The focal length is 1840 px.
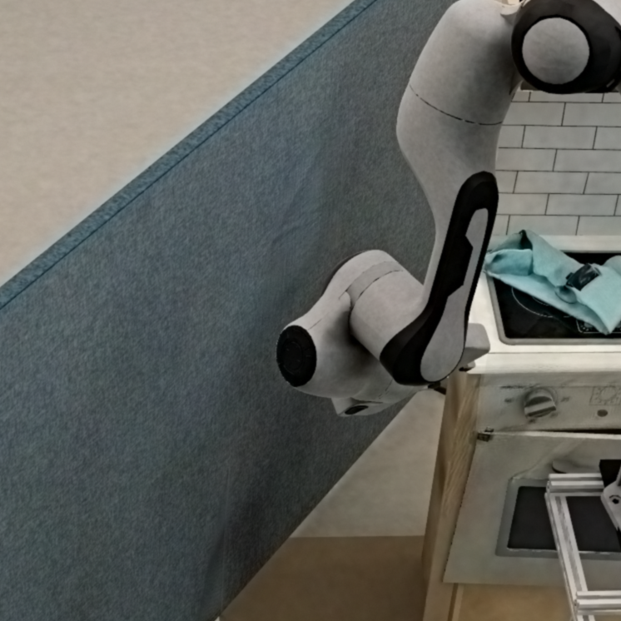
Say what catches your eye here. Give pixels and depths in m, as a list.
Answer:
- light blue cloth [586,296]: 2.437 m

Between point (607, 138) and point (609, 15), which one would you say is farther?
point (607, 138)

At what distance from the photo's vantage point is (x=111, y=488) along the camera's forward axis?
7.823 feet

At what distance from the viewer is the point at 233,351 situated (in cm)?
255.4

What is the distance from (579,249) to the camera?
2576mm

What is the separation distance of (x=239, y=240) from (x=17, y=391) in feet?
1.518

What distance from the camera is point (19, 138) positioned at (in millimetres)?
3859

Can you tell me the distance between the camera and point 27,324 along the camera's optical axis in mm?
2040

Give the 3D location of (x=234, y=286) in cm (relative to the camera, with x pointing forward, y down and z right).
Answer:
(247.3, -3.2, -10.2)

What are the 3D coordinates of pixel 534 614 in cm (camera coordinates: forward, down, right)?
(280.6, 46.7, 34.5)

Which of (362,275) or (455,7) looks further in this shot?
(362,275)

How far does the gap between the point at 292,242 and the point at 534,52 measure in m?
0.812

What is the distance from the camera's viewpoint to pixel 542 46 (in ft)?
5.973

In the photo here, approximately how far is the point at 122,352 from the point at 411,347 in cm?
42.8

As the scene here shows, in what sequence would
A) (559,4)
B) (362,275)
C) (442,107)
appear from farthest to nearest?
(362,275) → (442,107) → (559,4)

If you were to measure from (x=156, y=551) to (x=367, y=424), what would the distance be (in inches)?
26.47

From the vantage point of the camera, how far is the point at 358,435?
10.322 ft

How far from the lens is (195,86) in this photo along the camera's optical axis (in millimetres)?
4047
